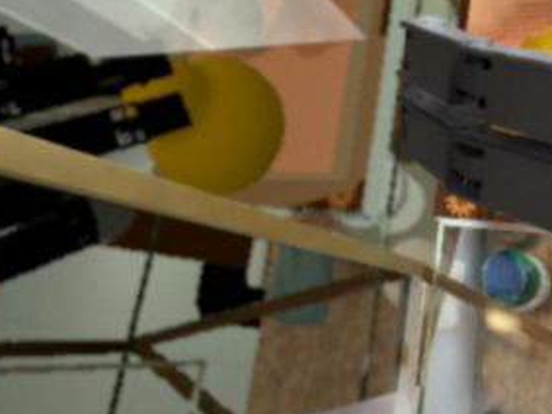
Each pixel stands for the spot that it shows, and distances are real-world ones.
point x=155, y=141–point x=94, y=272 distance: 2 inches
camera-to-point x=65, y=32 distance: 7 inches
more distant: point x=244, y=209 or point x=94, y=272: point x=244, y=209
